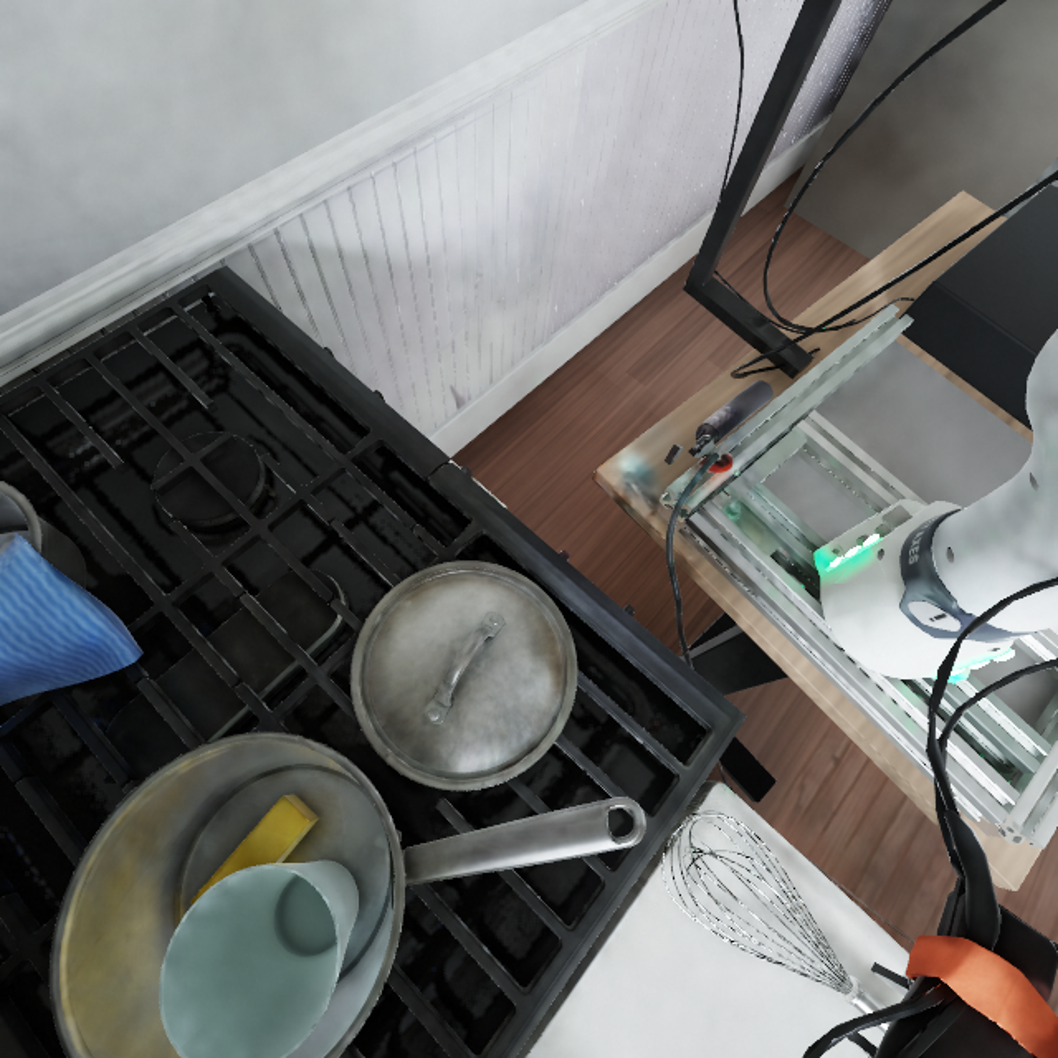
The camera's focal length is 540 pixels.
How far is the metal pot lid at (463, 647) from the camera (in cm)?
45.5
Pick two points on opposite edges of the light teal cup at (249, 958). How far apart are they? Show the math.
Real span ≈ 9.1 cm
Edge pixels: (164, 958), (343, 958)
Span in the image = 343 - 164 = 179 px
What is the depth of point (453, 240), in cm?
104.4
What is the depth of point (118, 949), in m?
0.337
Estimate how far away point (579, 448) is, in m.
1.684
